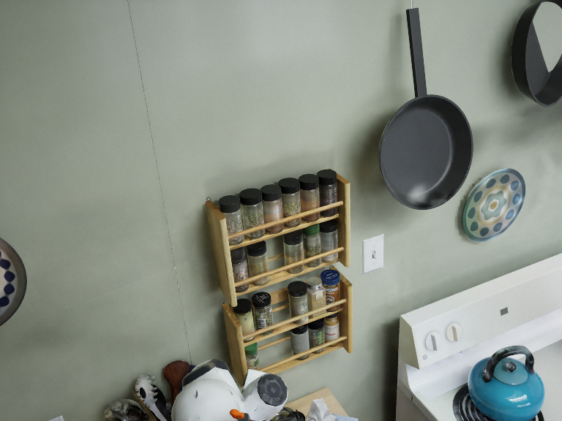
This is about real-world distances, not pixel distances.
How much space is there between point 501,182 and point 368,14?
68.4cm

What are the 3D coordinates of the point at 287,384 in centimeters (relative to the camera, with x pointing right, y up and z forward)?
(2.0, -50.9, 155.0)

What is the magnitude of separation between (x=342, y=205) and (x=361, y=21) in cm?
41.5

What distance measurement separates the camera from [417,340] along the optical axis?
1480 mm

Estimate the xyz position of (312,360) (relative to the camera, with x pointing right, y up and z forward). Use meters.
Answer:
(0.093, -0.442, 1.555)

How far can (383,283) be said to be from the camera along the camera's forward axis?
1.550 meters

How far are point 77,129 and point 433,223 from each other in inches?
39.37

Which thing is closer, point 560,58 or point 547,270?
point 560,58

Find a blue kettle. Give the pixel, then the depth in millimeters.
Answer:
(493, 400), 1419 millimeters

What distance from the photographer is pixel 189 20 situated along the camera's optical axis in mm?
1014

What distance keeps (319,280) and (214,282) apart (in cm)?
27.1

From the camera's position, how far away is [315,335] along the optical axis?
56.07 inches

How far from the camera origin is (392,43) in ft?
4.024

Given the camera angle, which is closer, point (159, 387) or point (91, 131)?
point (91, 131)

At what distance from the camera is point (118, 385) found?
4.253 ft

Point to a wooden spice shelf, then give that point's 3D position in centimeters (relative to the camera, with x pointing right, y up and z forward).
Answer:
[238,349], at (-10.2, -33.6, 128.3)

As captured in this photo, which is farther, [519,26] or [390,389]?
[390,389]

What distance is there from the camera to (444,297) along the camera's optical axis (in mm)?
1695

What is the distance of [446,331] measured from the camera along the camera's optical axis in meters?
1.515
